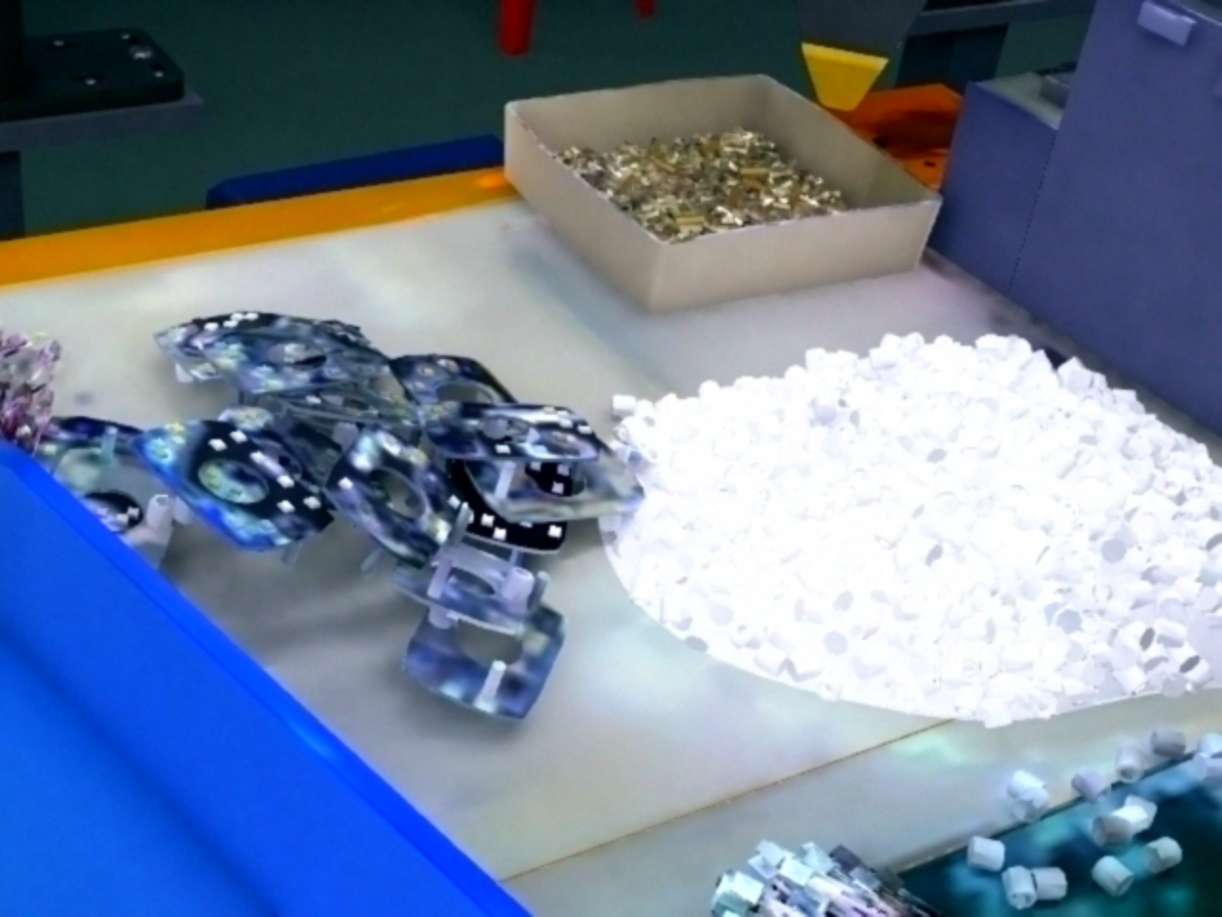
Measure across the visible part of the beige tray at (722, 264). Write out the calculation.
Actual size ~ 16.8 cm
Edge pixels: (540, 214), (904, 166)
Size in the image = sqrt((904 - 540)**2 + (214 - 166)**2) = 367 px
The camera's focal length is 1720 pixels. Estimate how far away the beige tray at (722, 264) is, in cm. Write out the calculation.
Distance from the camera = focal length * actual size / size in the image = 1720 * 16.8 / 367 = 78.7 cm
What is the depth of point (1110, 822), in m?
0.494
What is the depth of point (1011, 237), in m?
0.746
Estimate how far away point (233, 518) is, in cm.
50.5
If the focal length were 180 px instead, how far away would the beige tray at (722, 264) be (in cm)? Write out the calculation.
Distance from the camera = focal length * actual size / size in the image = 180 * 16.8 / 367 = 8.2 cm
